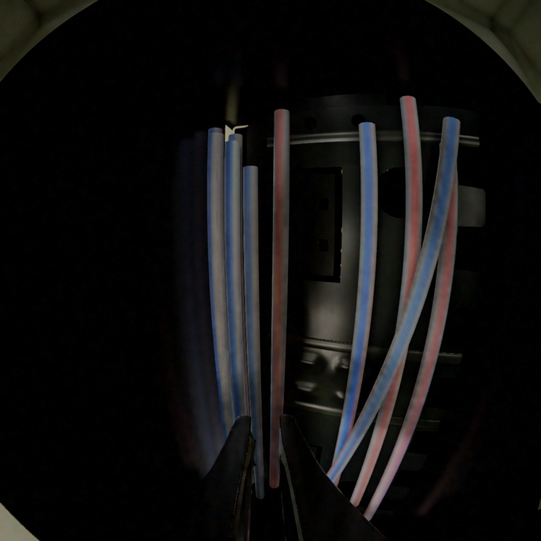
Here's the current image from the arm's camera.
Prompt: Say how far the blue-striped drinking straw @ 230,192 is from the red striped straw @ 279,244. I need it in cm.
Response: 2.6 cm

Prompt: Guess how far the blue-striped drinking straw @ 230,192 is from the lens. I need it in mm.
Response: 94 mm

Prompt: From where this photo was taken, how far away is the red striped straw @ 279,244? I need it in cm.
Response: 9.6 cm

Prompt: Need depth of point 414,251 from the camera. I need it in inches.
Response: 3.0 in

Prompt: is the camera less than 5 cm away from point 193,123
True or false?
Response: false

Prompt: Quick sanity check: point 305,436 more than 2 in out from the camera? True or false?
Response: true

